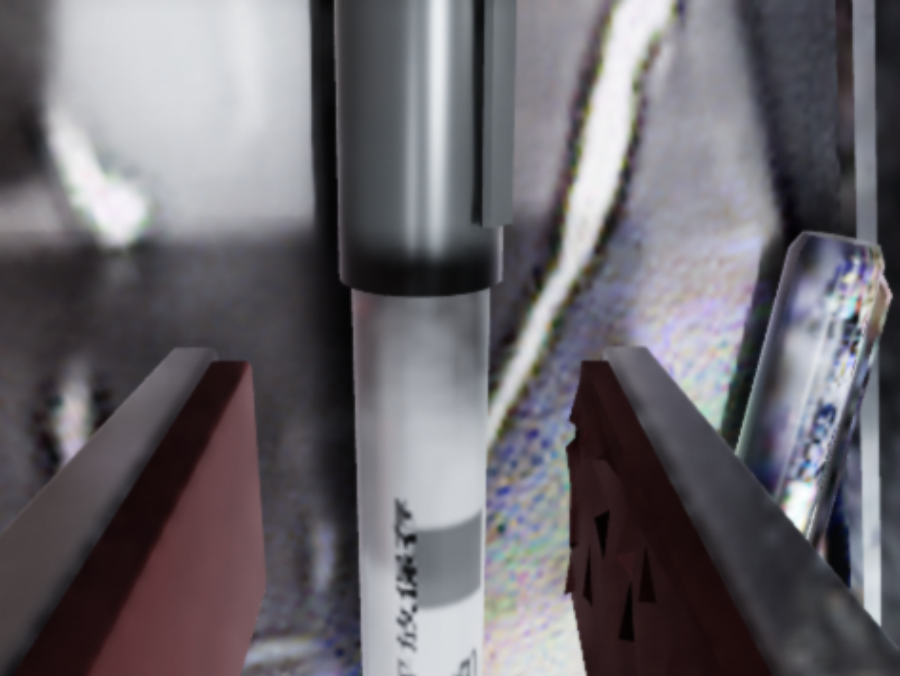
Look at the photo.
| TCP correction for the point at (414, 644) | Right 0 mm, then down 22 mm |
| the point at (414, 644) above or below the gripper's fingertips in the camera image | Below |
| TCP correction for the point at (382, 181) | Left 2 mm, then up 24 mm |
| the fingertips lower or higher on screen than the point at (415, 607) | Higher |
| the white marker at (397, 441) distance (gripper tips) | 8 mm |
